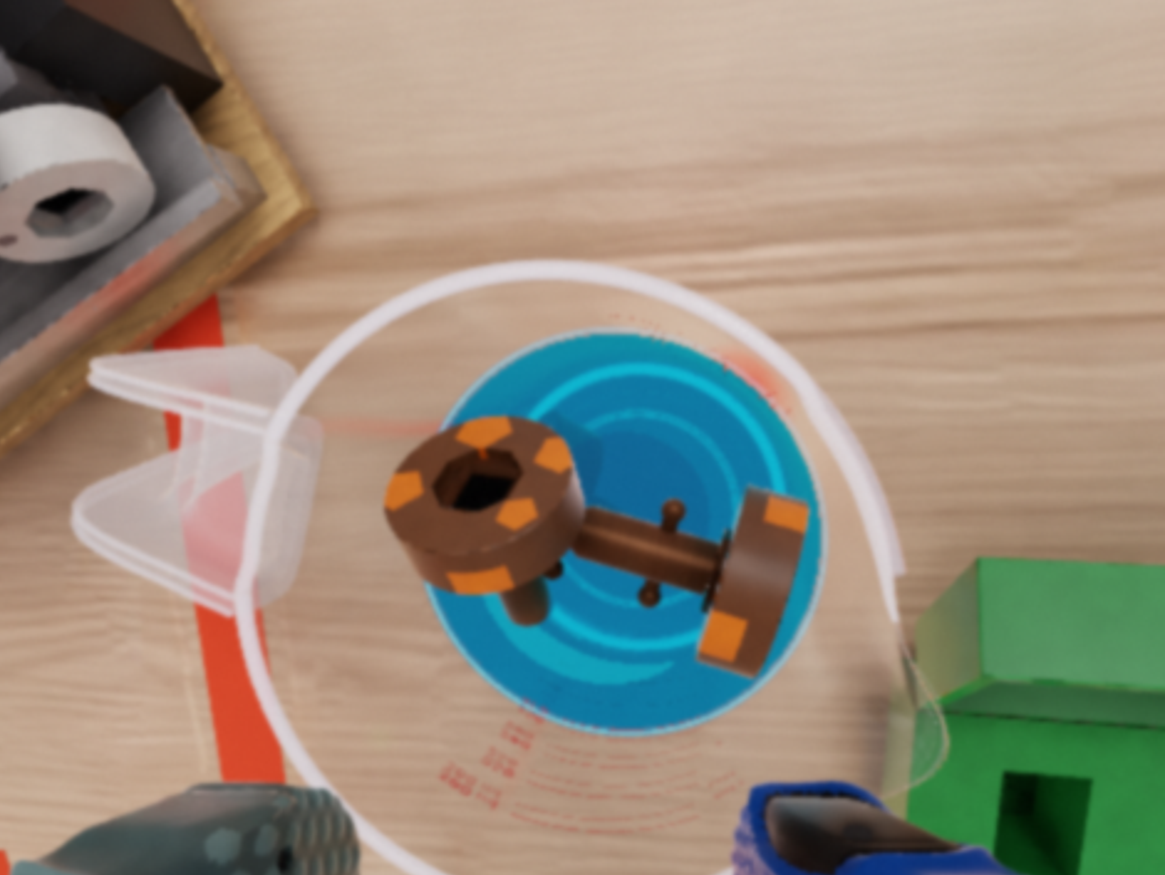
- object width the brown wheel seen at (514, 516) (centimetres): 3.5
